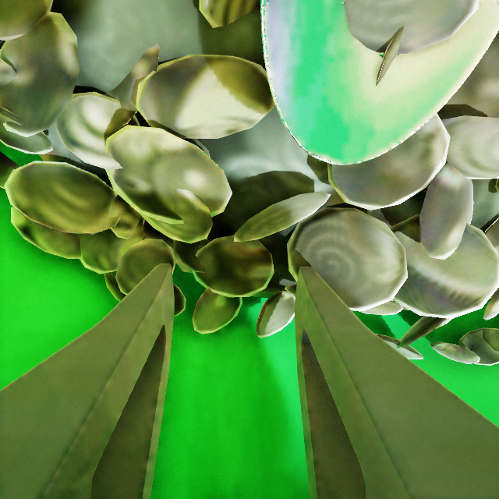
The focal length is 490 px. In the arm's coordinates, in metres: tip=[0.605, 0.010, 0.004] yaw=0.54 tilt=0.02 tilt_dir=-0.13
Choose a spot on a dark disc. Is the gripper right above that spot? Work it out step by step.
Dark disc: pixel (235, 260)
Going straight down, the gripper lands at: (235, 268)
Error right in the picture ≈ 0.000 m
Error up in the picture ≈ 0.002 m
Picture right, in the arm's axes = (cos(yaw), sin(yaw)) = (cos(0.54), sin(0.54)) = (0.858, 0.514)
Picture up, in the arm's axes = (-sin(yaw), cos(yaw)) = (-0.514, 0.858)
Move = error right × picture right + error up × picture up = 0.000 × (0.858, 0.514) + 0.002 × (-0.514, 0.858) = (-0.001, 0.002) m
Goal = tip + move = (0.605, 0.010) + (-0.001, 0.002) = (0.604, 0.012) m
Distance to move = √((-0.001)² + 0.002²) = 0.002 m
Lined up (within 0.02 m)? 0.002 < 0.02, so yes
